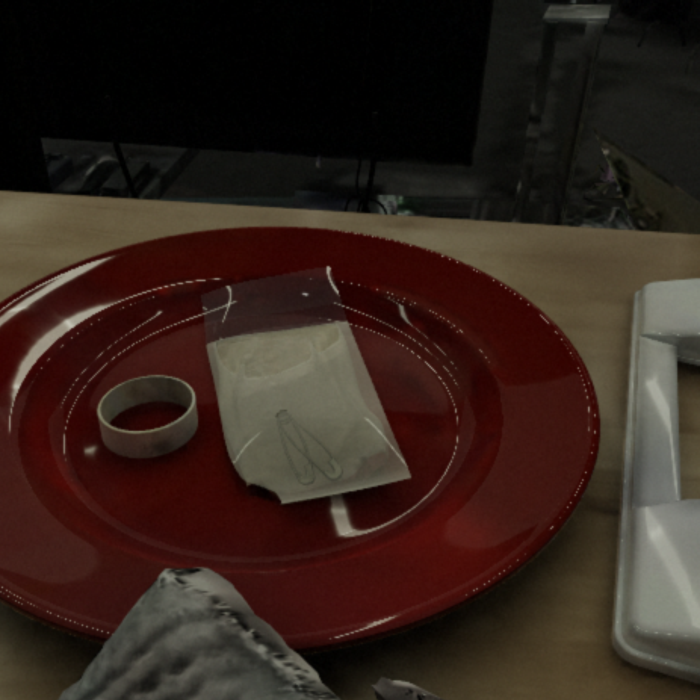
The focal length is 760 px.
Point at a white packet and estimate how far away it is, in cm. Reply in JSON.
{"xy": [265, 371], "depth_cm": 31.9}
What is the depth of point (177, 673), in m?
0.15
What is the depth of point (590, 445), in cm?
26.6
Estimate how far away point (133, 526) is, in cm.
26.0
